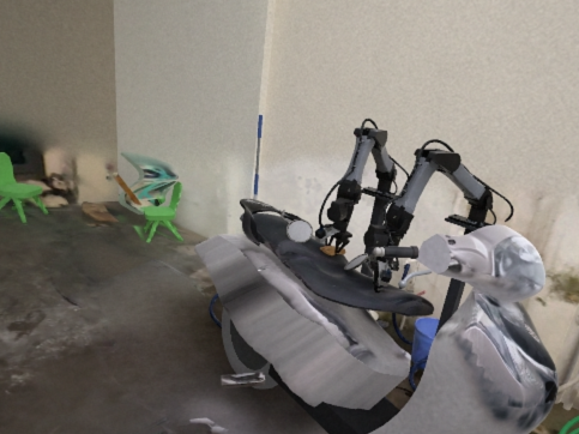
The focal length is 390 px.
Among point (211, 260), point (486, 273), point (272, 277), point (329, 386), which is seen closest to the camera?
point (486, 273)

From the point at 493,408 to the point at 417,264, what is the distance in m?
1.578

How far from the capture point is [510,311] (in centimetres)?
97.7

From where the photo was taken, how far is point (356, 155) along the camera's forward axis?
4.737 feet

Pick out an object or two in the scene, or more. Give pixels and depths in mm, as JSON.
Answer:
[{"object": "round side mirror", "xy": [305, 231], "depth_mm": 1595}, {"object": "silver scooter", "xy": [341, 369], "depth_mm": 1296}]

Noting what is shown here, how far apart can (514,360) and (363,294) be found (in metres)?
0.525

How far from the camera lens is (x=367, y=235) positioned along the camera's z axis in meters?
1.260

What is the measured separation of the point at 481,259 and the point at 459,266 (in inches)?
2.44

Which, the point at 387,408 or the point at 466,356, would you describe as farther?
the point at 387,408

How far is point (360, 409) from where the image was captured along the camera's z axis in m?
1.352

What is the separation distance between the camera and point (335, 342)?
1.284 metres

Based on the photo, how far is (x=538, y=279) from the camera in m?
0.946

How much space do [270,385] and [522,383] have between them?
1.157 m

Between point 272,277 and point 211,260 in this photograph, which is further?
point 211,260

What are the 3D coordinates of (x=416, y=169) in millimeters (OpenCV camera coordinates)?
(414, -153, 1251)

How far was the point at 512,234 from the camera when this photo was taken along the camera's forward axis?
100.2 cm

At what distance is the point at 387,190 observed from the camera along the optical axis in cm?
176.5

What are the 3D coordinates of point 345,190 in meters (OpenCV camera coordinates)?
(0.212, -0.099, 1.449)
